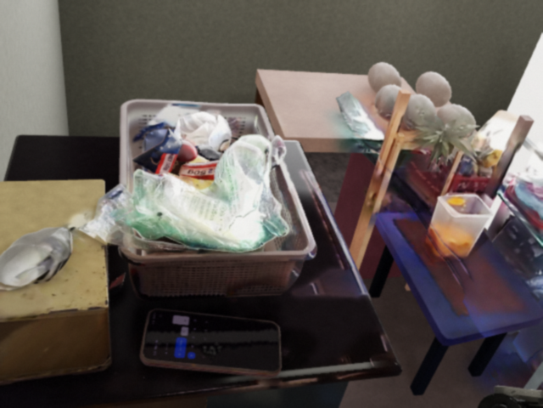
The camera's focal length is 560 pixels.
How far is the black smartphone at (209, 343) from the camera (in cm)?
66.1
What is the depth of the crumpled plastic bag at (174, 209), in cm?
66.3
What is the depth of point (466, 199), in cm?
202.1
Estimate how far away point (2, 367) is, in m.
0.586
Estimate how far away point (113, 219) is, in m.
0.658
